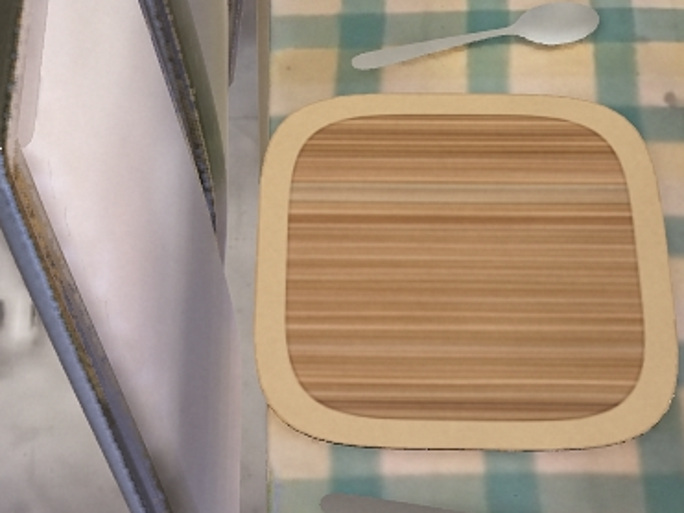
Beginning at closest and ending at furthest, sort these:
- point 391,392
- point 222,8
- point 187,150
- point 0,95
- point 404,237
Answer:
point 0,95
point 391,392
point 404,237
point 187,150
point 222,8

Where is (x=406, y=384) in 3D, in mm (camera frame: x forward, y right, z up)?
(1137, 38, -75)

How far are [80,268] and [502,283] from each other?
0.972ft

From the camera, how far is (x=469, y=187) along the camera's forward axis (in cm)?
123.3

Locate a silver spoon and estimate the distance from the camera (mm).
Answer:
(557, 21), 1328 mm

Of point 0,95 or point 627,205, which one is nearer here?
point 0,95

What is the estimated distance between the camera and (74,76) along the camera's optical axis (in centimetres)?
100.9

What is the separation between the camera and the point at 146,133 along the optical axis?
1175mm

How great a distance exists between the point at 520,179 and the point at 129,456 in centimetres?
32.4

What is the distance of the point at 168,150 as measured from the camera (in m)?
1.236

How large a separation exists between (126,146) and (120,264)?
3.27 inches

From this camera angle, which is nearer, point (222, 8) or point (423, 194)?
point (423, 194)

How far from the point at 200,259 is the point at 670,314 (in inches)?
12.71

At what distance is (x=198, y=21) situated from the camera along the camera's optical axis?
1491 mm

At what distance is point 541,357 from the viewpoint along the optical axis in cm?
115.0

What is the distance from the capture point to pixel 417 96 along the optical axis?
4.208 feet

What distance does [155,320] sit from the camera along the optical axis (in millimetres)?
1141

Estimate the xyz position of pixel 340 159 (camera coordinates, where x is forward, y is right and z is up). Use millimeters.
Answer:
(1248, -1, 62)
